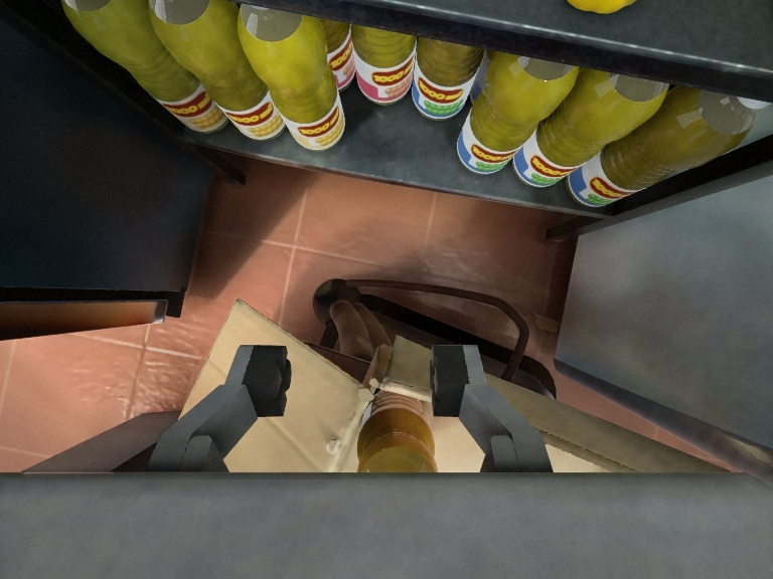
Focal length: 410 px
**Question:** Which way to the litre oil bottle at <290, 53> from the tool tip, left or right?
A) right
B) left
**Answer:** B

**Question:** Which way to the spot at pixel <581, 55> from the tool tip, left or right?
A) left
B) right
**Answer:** B

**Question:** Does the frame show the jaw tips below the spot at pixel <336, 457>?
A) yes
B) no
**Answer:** B

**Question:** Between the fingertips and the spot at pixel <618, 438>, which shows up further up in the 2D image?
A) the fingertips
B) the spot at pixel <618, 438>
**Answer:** A

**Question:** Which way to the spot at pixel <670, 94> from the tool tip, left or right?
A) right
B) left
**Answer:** A

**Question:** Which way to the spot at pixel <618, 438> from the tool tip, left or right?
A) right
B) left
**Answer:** A

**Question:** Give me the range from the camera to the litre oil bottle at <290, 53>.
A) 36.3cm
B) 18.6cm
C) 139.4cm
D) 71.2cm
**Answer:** A

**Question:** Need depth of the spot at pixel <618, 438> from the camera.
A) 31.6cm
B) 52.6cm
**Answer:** A

